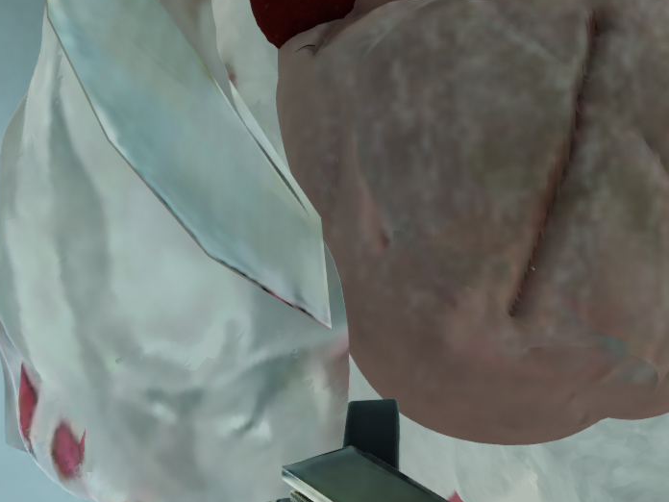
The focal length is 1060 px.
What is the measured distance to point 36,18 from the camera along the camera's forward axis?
0.381 meters

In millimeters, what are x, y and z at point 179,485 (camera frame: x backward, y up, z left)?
(-221, -48, 32)

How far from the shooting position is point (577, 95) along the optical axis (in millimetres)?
274

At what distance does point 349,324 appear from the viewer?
25.4 centimetres

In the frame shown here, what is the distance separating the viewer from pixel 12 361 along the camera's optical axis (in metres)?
0.292

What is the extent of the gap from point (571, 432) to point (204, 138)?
117 millimetres

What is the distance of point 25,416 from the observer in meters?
0.243

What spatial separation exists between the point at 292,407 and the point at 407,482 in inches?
4.54

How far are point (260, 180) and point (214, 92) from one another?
0.023 meters

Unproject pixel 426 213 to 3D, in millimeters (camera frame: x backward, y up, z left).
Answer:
(-237, 8, -21)

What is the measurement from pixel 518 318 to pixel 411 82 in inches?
2.73

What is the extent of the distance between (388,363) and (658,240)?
0.220 feet

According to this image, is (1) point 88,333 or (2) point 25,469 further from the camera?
(2) point 25,469

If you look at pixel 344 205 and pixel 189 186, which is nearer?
pixel 189 186

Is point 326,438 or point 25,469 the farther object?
point 25,469

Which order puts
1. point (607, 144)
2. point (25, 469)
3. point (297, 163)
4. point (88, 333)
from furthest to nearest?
point (25, 469)
point (297, 163)
point (607, 144)
point (88, 333)

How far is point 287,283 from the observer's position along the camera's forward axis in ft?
0.626

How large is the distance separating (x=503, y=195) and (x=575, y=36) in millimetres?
68

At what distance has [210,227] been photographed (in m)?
0.179

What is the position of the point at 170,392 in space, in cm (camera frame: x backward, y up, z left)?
(-22.5, -3.0, 3.4)

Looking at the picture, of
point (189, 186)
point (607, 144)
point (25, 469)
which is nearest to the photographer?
point (189, 186)

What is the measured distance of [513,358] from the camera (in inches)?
8.85

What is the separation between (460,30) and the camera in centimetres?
27.5
